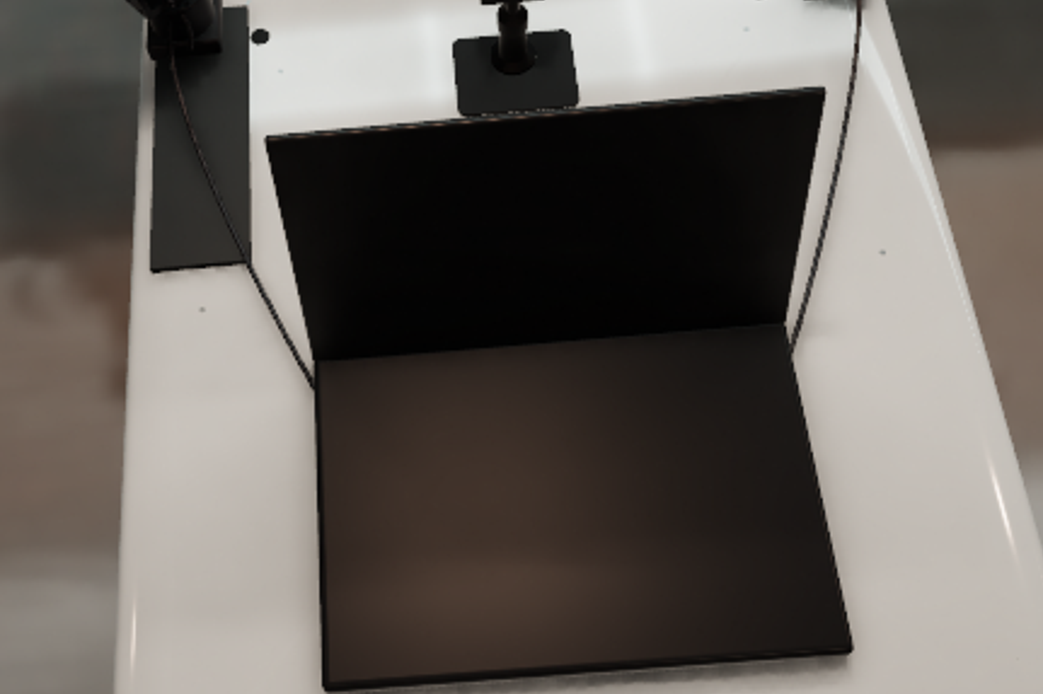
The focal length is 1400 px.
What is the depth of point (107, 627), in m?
1.80
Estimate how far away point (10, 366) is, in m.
1.99
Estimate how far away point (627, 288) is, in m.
1.07
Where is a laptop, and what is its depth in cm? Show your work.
Pixel: (642, 450)
Opposite edges: (545, 111), (592, 674)
Size in the image = √((592 − 545)² + (674 − 111)²) = 565 px
Actual size ≈ 40.4 cm
Depth = focal length × actual size ÷ size in the image = 1400 × 40.4 ÷ 565 = 100.1 cm
